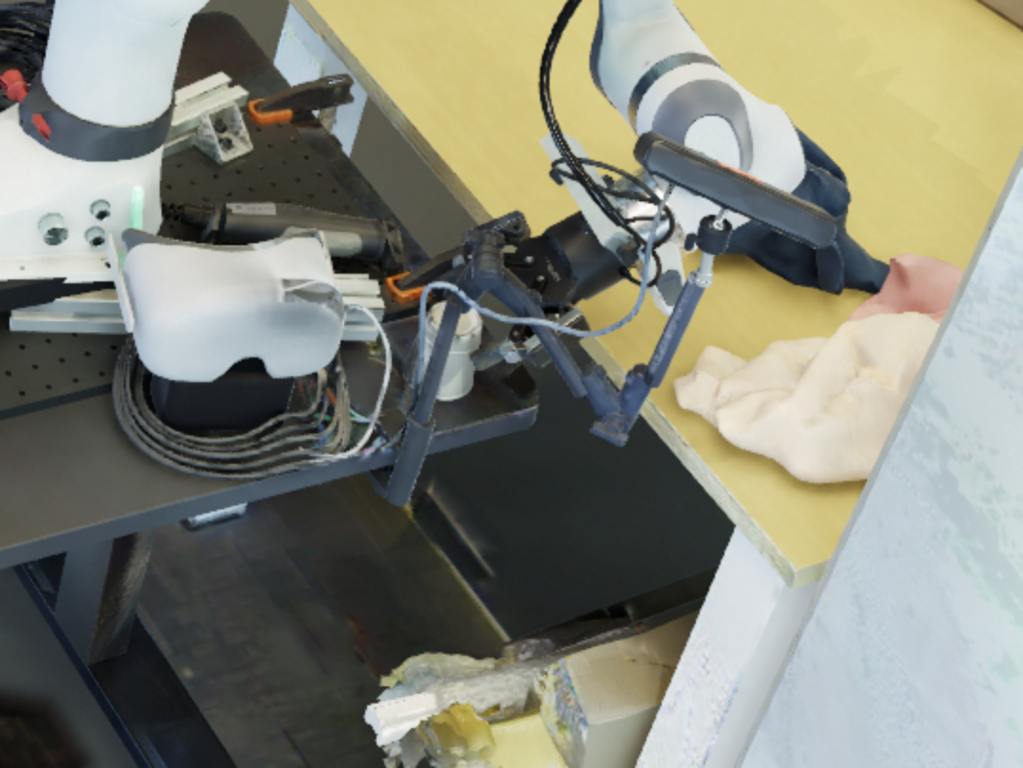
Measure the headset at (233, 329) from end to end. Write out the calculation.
True size ≈ 18.1 cm
Edges: (125, 329), (341, 329)
Size in the image = 341 − 125 = 216 px
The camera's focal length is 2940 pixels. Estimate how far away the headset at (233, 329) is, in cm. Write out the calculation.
Distance = focal length × true size ÷ size in the image = 2940 × 18.1 ÷ 216 = 246.4 cm
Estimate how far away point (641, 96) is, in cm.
252.9
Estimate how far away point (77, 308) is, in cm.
253.6
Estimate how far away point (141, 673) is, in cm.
323.0
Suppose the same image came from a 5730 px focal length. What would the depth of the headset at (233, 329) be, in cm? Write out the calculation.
Distance = focal length × true size ÷ size in the image = 5730 × 18.1 ÷ 216 = 480.2 cm
